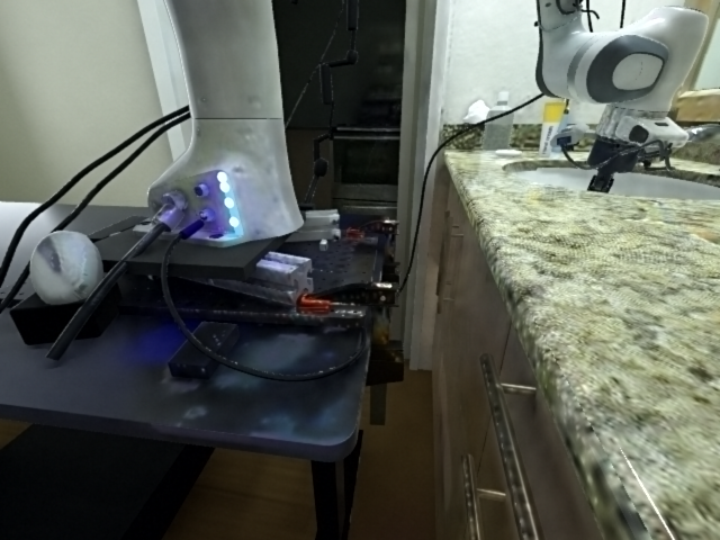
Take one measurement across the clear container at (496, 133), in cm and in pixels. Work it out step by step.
Physical size ≈ 7.6 cm
Edge pixels: (484, 130), (511, 133)
Size in pixels = √((511 − 484)² + (133 − 130)²) = 27 px
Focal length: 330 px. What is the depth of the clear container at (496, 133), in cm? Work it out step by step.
Distance = focal length × physical size / size in pixels = 330 × 7.6 / 27 = 92.9 cm
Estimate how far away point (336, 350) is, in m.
0.325
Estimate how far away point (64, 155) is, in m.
1.313
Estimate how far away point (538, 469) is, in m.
0.224
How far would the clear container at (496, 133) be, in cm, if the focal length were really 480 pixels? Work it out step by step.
Distance = focal length × physical size / size in pixels = 480 × 7.6 / 27 = 135.1 cm
